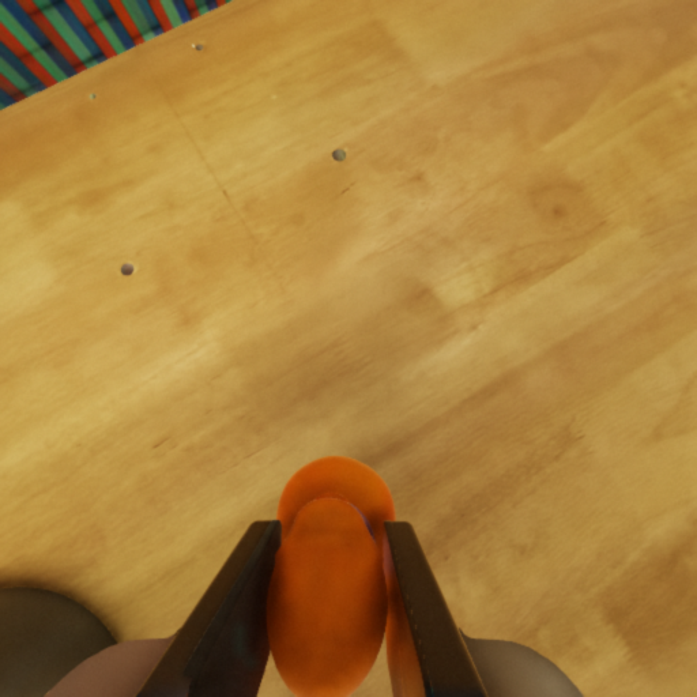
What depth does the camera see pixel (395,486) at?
From the viewpoint of this photo, pixel (395,486) is 14.6 cm away.
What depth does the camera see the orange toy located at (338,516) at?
From the viewpoint of this photo, the orange toy located at (338,516) is 4.9 cm away.
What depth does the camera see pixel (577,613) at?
From the viewpoint of this photo, pixel (577,613) is 13.8 cm away.
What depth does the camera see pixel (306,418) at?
From the viewpoint of this photo, pixel (306,418) is 15.1 cm away.
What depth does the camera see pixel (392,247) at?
From the viewpoint of this photo, pixel (392,247) is 16.7 cm away.
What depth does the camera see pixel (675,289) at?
From the viewpoint of this photo, pixel (675,289) is 16.3 cm away.
